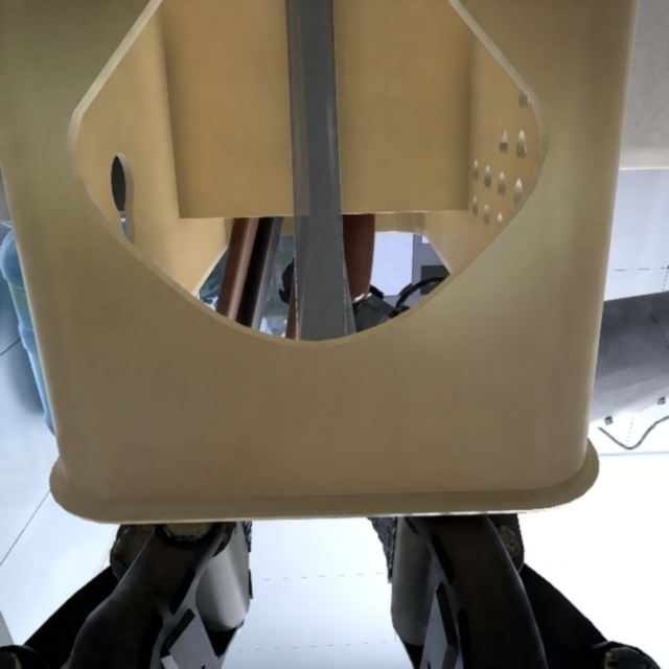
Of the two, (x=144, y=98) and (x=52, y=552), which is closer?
(x=144, y=98)

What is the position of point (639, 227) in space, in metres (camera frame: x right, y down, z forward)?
(0.678, -0.239, 1.165)

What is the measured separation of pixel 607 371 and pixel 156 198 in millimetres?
451

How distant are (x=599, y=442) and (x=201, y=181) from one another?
4.970 ft

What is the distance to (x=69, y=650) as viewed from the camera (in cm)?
7.8

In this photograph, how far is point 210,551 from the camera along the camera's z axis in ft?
0.261

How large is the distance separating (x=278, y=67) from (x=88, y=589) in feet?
0.336

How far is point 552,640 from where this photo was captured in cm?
7.9

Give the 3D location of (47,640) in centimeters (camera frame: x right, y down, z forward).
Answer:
(-4.4, 4.6, 7.9)

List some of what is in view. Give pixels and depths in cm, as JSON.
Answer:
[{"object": "clear grey plastic spoon", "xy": [319, 86], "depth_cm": 9.7}, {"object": "brown wooden chopstick", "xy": [235, 261], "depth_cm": 17.8}]

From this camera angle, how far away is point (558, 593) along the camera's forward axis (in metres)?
0.085

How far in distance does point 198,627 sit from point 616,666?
2.31 inches

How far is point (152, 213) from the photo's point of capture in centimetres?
10.1

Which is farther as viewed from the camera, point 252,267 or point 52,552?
point 52,552

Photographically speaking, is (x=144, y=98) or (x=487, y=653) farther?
(x=144, y=98)

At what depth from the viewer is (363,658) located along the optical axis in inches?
67.42

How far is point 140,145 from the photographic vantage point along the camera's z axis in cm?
9.4

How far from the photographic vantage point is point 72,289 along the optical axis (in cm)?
5.3
